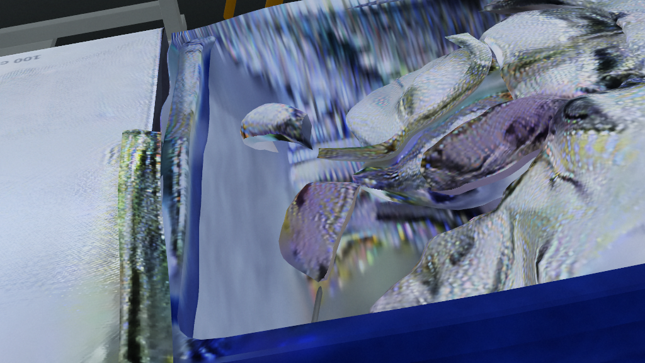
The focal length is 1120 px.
pixel column 171, row 210 observed depth = 66.5 cm
depth of pixel column 421, row 282 = 70.7 cm
viewer distance to pixel column 400, row 224 = 79.4 cm
pixel column 579, row 321 depth value = 53.6 cm
distance from camera to pixel column 548, row 292 = 53.7 cm
pixel column 366, row 323 distance to camera = 53.9 cm
distance from pixel column 171, row 210 to pixel column 548, row 292 = 23.8 cm
pixel column 604, row 316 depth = 53.6 cm
